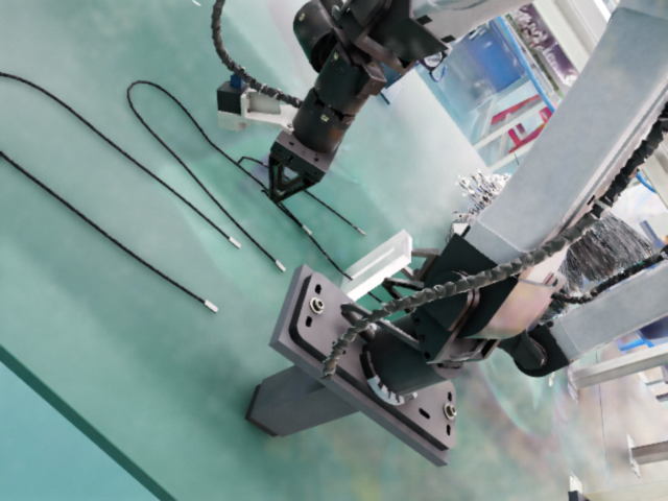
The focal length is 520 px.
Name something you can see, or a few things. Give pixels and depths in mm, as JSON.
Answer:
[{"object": "single black cable", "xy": [280, 266], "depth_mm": 669}, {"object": "white slotted block", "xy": [376, 263], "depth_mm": 706}]

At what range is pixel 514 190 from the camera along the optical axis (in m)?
0.368

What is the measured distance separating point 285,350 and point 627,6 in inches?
12.85

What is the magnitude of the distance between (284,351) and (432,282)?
0.408 feet

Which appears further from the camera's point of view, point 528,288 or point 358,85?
point 358,85

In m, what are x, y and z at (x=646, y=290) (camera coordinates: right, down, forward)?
(0.362, 0.047, 0.603)

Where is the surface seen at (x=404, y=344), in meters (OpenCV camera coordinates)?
(0.055, 0.074, 0.409)

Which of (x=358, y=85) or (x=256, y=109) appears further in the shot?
(x=256, y=109)

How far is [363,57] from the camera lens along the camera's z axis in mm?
512

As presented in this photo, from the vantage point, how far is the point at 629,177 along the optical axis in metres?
0.344

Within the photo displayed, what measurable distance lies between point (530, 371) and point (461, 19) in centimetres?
44.8

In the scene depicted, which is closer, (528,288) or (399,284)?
(528,288)

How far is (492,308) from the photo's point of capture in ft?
1.184

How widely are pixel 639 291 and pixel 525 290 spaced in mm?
329

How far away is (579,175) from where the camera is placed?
340mm

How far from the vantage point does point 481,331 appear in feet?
1.201

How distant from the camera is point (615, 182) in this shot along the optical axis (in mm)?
346

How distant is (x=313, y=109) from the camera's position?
540 mm
